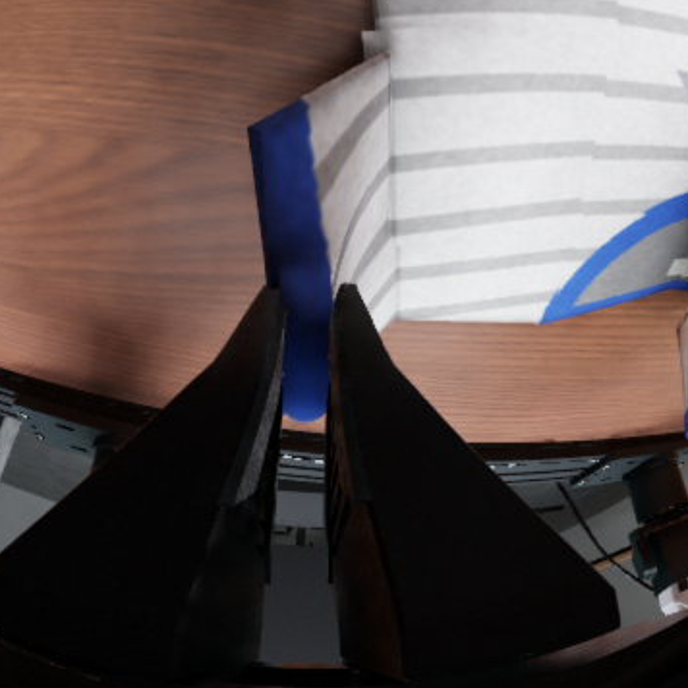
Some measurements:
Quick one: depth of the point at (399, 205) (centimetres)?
14.2 centimetres.
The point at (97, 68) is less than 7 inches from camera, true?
Yes.
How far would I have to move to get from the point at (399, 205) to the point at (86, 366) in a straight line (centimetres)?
22.6 centimetres.
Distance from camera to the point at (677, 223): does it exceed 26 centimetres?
No.
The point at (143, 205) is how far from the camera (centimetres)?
15.3 centimetres.
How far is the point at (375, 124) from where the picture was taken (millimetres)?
103 millimetres.
